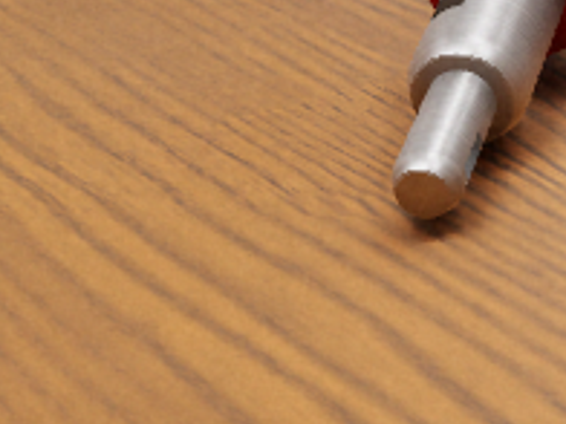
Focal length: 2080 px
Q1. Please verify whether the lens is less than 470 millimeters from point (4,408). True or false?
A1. true

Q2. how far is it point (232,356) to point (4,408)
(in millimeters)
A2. 28 millimeters

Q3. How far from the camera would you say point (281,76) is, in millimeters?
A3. 342 millimeters

